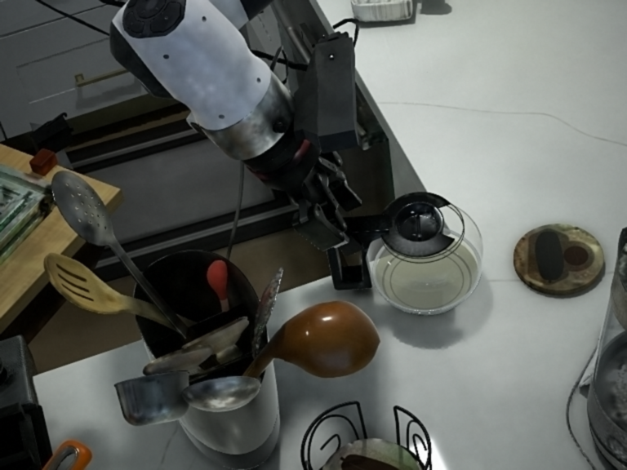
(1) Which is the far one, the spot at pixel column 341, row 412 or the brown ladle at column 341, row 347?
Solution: Out of the spot at pixel column 341, row 412 and the brown ladle at column 341, row 347, the one further from the camera is the spot at pixel column 341, row 412.
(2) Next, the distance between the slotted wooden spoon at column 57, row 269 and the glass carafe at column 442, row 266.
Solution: Going straight from the slotted wooden spoon at column 57, row 269 to the glass carafe at column 442, row 266 covers 0.41 m.
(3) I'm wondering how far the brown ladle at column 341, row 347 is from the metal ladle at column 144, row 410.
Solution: A straight line from the metal ladle at column 144, row 410 to the brown ladle at column 341, row 347 would be 0.18 m long.
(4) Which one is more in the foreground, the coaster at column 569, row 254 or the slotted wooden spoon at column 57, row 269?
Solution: Comparing the coaster at column 569, row 254 and the slotted wooden spoon at column 57, row 269, the smaller distance from the camera belongs to the slotted wooden spoon.
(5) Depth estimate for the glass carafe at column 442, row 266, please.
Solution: Relative to the camera, the glass carafe at column 442, row 266 sits at a depth of 1.30 m.
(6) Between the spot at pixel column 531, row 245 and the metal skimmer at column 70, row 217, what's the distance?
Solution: distance from the spot at pixel column 531, row 245 to the metal skimmer at column 70, row 217 is roughly 0.53 m
